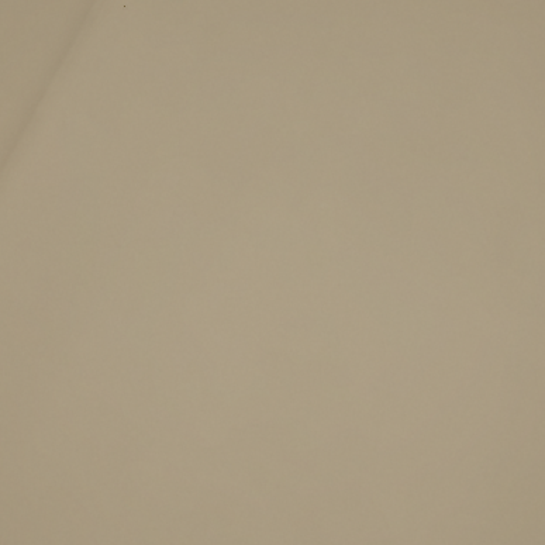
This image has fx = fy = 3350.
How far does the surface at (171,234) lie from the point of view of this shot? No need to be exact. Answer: The surface at (171,234) has a depth from the camera of 43cm.
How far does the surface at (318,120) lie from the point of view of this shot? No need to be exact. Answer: The surface at (318,120) has a depth from the camera of 43cm.
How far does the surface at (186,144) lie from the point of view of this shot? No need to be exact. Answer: The surface at (186,144) has a depth from the camera of 44cm.
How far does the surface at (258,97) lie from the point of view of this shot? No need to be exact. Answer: The surface at (258,97) has a depth from the camera of 43cm.
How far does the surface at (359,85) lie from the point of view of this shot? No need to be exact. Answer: The surface at (359,85) has a depth from the camera of 42cm.
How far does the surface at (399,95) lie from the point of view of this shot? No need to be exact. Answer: The surface at (399,95) has a depth from the camera of 42cm.
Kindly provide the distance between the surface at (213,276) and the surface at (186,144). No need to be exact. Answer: The distance separating the surface at (213,276) and the surface at (186,144) is roughly 2cm.
